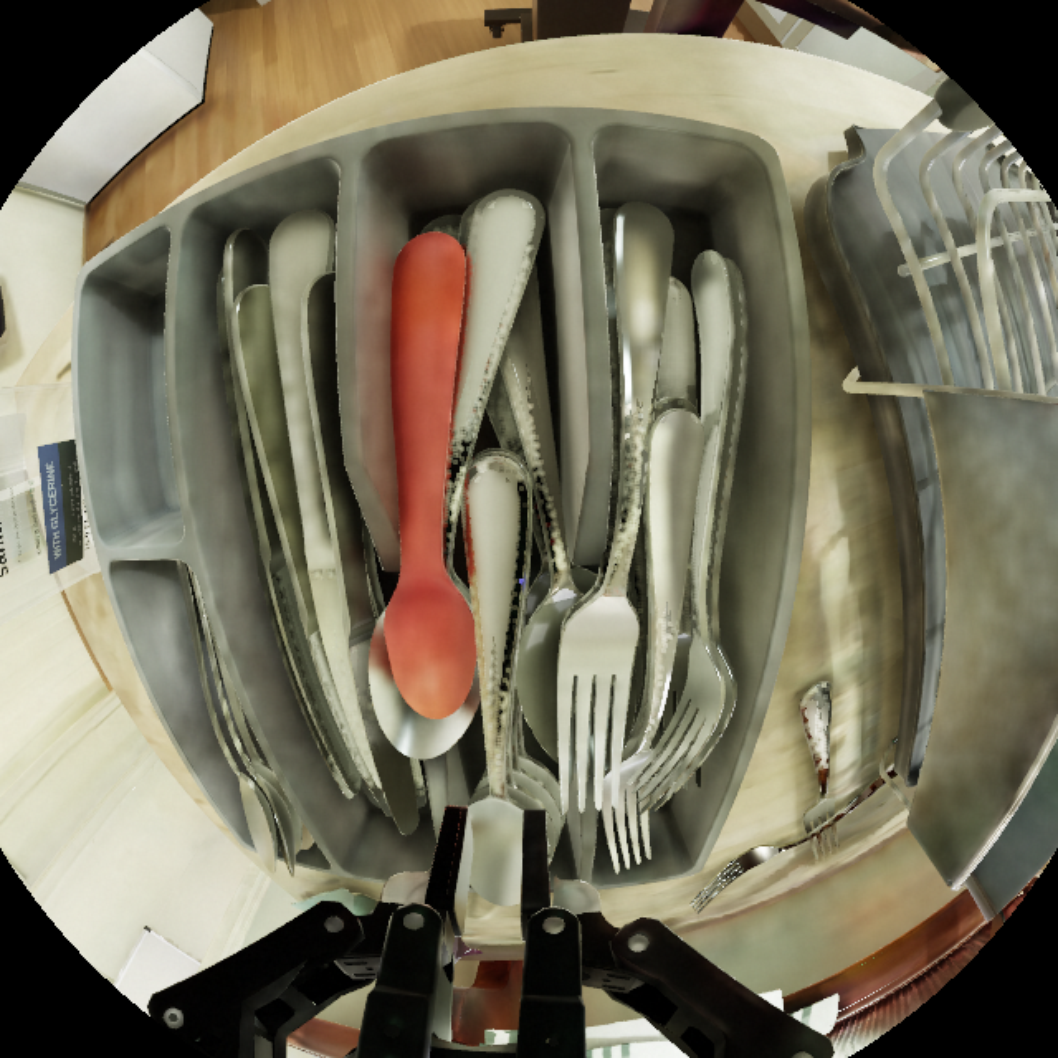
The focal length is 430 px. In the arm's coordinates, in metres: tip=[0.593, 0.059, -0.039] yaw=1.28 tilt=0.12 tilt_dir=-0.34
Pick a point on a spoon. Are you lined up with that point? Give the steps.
Spoon: pixel (496, 590)
Spot straight below the gripper: (502, 764)
Gap right in the image ≈ 0.000 m
Gap up in the image ≈ 0.065 m
Image right, in the arm's axes = (cos(yaw), sin(yaw)) = (cos(1.28), sin(1.28)) = (0.287, 0.958)
Image up, in the arm's axes = (-sin(yaw), cos(yaw)) = (-0.958, 0.287)
Move = gap right × image right + gap up × image up = 0.000 × (0.287, 0.958) + 0.065 × (-0.958, 0.287) = (-0.062, 0.019) m
Target = tip + move = (0.593, 0.059) + (-0.062, 0.019) = (0.531, 0.078) m
Length of the move = √((-0.062)² + 0.019²) = 0.065 m
Lined up (within 0.02 m)? 0.065 ≥ 0.02, so no
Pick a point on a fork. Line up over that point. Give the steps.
Fork: pixel (584, 638)
Spot straight below the gripper: (502, 764)
Gap right in the image ≈ 0.028 m
Gap up in the image ≈ 0.047 m
Image right, in the arm's axes = (cos(yaw), sin(yaw)) = (cos(1.28), sin(1.28)) = (0.287, 0.958)
Image up, in the arm's axes = (-sin(yaw), cos(yaw)) = (-0.958, 0.287)
Move = gap right × image right + gap up × image up = 0.028 × (0.287, 0.958) + 0.047 × (-0.958, 0.287) = (-0.037, 0.040) m
Target = tip + move = (0.593, 0.059) + (-0.037, 0.040) = (0.556, 0.099) m
Length of the move = √((-0.037)² + 0.040²) = 0.054 m
Lined up before the move (within 0.02 m)? 0.054 ≥ 0.02, so no
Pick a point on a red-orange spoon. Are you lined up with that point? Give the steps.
Red-orange spoon: pixel (424, 617)
Spot straight below the gripper: (502, 764)
Gap right in the image ≈ -0.026 m
Gap up in the image ≈ 0.051 m
Image right, in the arm's axes = (cos(yaw), sin(yaw)) = (cos(1.28), sin(1.28)) = (0.287, 0.958)
Image up, in the arm's axes = (-sin(yaw), cos(yaw)) = (-0.958, 0.287)
Move = gap right × image right + gap up × image up = -0.026 × (0.287, 0.958) + 0.051 × (-0.958, 0.287) = (-0.056, -0.010) m
Target = tip + move = (0.593, 0.059) + (-0.056, -0.010) = (0.537, 0.049) m
Length of the move = √((-0.056)² + (-0.010)²) = 0.057 m
Lined up (within 0.02 m)? 0.057 ≥ 0.02, so no
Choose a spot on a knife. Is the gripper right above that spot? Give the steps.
Knife: pixel (255, 349)
Spot straight below the gripper: (502, 764)
Gap right in the image ≈ -0.078 m
Gap up in the image ≈ 0.144 m
Image right, in the arm's axes = (cos(yaw), sin(yaw)) = (cos(1.28), sin(1.28)) = (0.287, 0.958)
Image up, in the arm's axes = (-sin(yaw), cos(yaw)) = (-0.958, 0.287)
Move = gap right × image right + gap up × image up = -0.078 × (0.287, 0.958) + 0.144 × (-0.958, 0.287) = (-0.160, -0.033) m
Target = tip + move = (0.593, 0.059) + (-0.160, -0.033) = (0.433, 0.026) m
Length of the move = √((-0.160)² + (-0.033)²) = 0.163 m
Lined up (within 0.02 m)? 0.163 ≥ 0.02, so no
